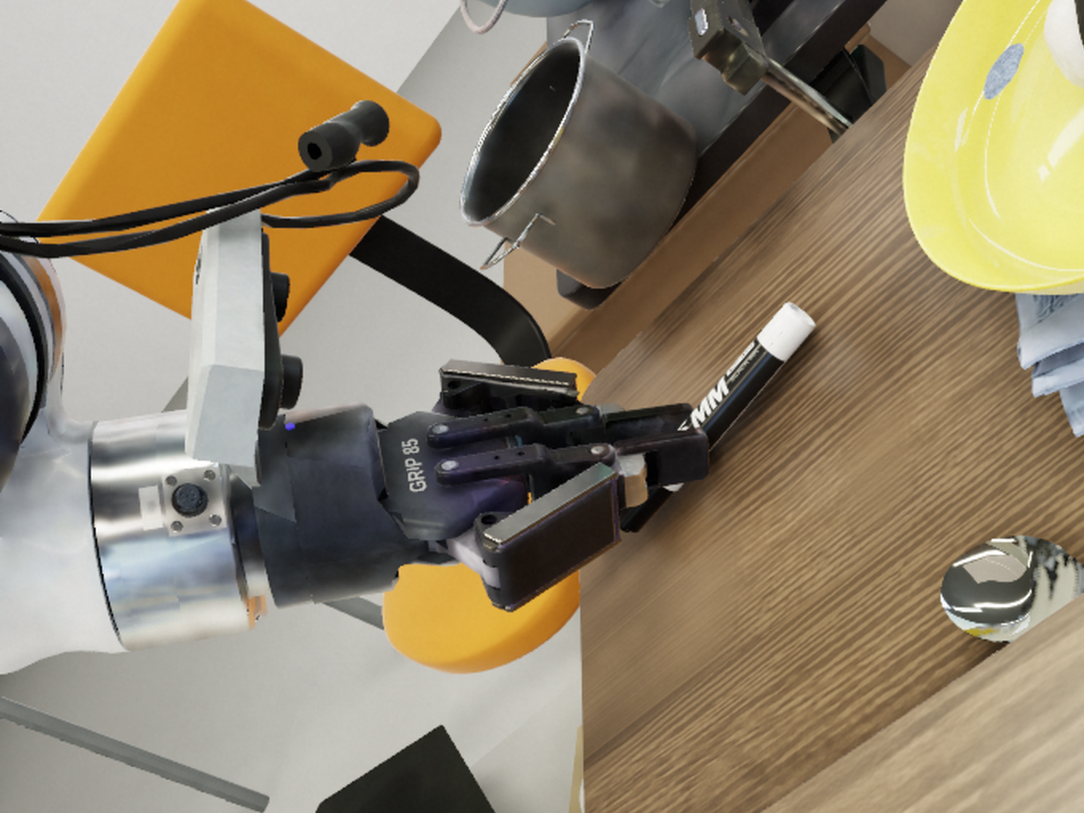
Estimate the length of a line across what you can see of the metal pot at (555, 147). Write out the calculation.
Real size ≈ 10.3 cm
Opposite edges: (484, 260), (653, 99)
Size in pixels = √((653 − 484)² + (260 − 99)²) = 233 px
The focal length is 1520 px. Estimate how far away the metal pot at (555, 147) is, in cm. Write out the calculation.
Distance from the camera = focal length × real size ÷ size in pixels = 1520 × 10.3 ÷ 233 = 67.2 cm
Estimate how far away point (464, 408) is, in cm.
63.4
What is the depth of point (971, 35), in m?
0.523
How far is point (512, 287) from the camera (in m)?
2.009
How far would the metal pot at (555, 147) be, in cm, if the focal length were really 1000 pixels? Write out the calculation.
Distance from the camera = focal length × real size ÷ size in pixels = 1000 × 10.3 ÷ 233 = 44.2 cm
